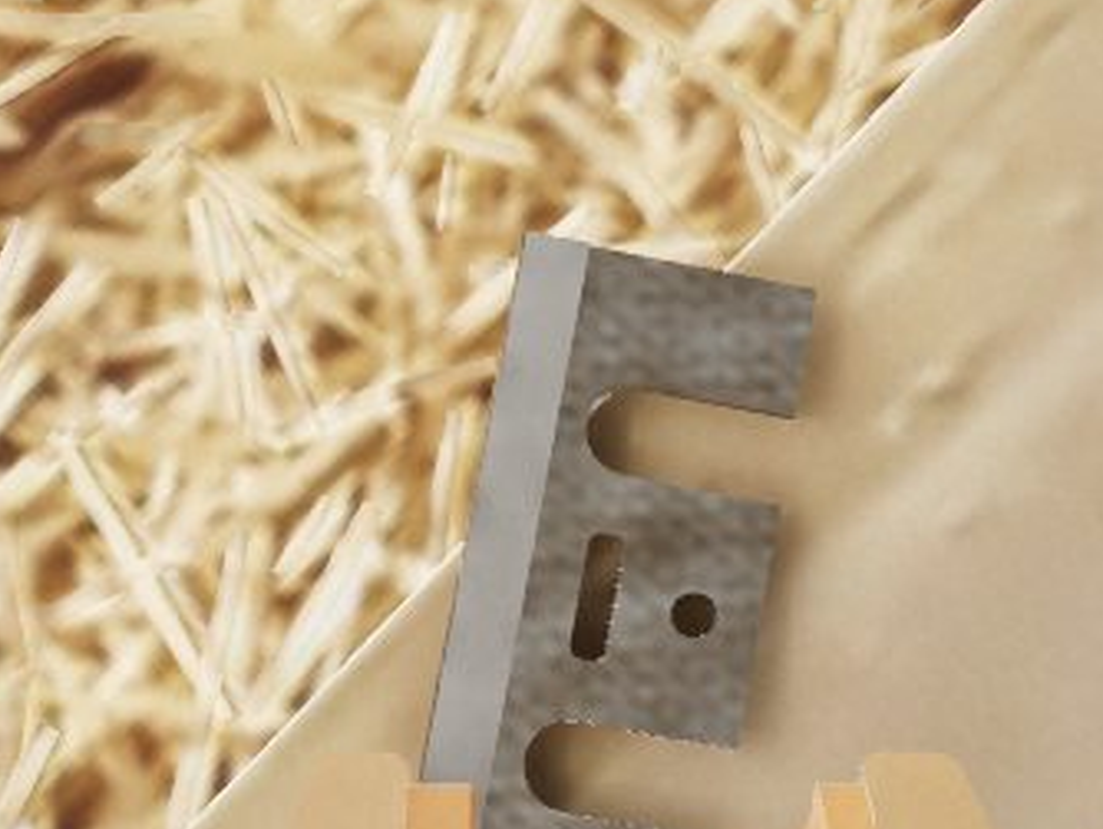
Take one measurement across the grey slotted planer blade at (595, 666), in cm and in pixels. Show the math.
Real size ≈ 2.5 cm
Edge pixels: (442, 640), (746, 693)
Size in pixels = √((746 - 442)² + (693 - 640)²) = 309 px
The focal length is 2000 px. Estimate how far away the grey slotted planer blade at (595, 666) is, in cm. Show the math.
Distance from the camera = focal length × real size / size in pixels = 2000 × 2.5 / 309 = 16.2 cm
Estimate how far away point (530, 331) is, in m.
0.162
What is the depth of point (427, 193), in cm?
23.3
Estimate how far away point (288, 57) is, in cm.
23.6
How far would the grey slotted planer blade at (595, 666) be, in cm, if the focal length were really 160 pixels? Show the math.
Distance from the camera = focal length × real size / size in pixels = 160 × 2.5 / 309 = 1.3 cm
